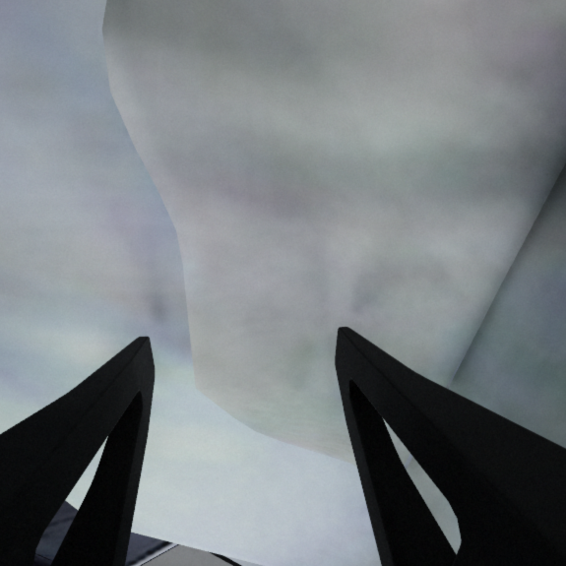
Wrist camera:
> please estimate depth for the spot at pixel (554, 427)
~10.9 cm
> Compute the depth of the spot at pixel (474, 220) in camera coordinates.
~11.6 cm
> Along the viewing direction, how far away is the spot at pixel (296, 244)?
~11.2 cm
